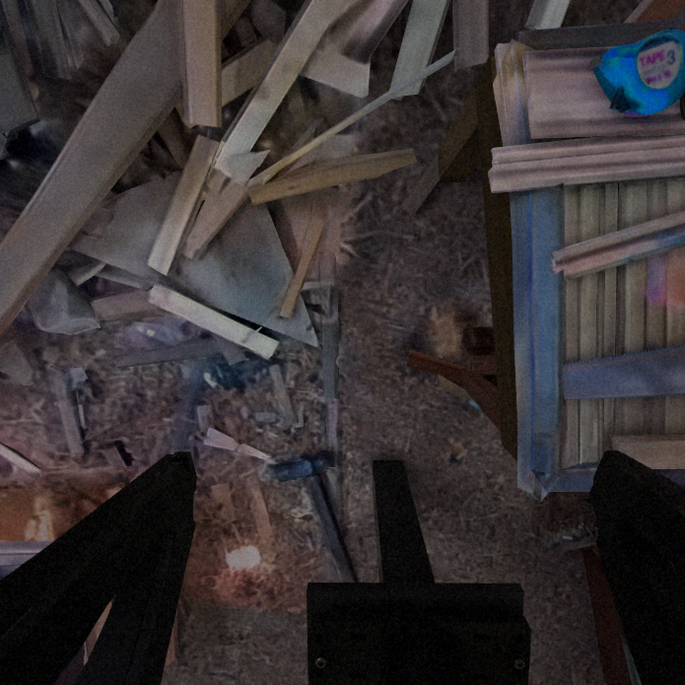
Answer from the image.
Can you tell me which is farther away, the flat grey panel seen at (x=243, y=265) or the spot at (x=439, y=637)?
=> the flat grey panel seen at (x=243, y=265)
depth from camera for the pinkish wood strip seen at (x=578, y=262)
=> approx. 0.358 m
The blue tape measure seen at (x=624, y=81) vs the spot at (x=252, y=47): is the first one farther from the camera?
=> no
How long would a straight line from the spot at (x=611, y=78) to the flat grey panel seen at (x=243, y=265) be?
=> approx. 0.529 m
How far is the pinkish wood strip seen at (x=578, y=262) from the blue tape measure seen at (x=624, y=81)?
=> approx. 0.135 m
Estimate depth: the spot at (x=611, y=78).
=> approx. 0.311 m
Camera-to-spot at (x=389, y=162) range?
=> approx. 0.638 m
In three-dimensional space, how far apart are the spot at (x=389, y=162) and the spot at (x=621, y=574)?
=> approx. 0.642 m
